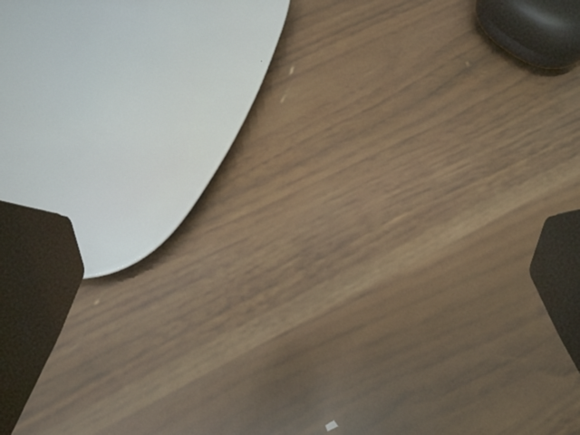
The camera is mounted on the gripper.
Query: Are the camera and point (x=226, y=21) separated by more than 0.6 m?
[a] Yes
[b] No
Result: b
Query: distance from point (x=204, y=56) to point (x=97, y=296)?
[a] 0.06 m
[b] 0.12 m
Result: b
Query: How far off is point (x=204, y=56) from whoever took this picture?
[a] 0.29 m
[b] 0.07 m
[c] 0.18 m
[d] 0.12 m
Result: a
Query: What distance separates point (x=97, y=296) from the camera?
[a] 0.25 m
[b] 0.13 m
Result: a
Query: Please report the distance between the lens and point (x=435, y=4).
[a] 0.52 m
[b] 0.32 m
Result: b
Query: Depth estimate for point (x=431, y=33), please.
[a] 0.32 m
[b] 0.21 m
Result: a
